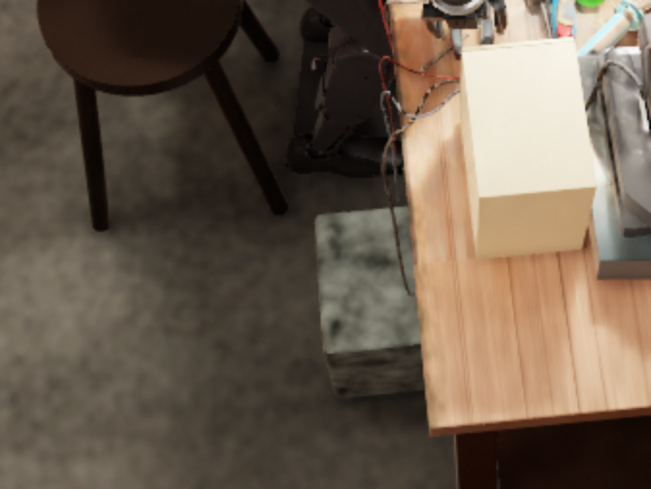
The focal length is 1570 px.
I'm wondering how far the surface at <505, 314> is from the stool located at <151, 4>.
Approx. 0.8 meters.
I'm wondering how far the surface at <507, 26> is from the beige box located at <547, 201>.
Approx. 0.3 meters.
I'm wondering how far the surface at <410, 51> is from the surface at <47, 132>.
Approx. 1.0 meters.
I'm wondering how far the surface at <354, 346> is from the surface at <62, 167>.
Approx. 0.7 meters.
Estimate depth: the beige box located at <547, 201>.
Approx. 1.7 meters.
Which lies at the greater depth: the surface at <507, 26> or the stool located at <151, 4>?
The stool located at <151, 4>.
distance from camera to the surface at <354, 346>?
Approx. 2.3 meters.
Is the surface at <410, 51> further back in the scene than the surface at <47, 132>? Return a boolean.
False
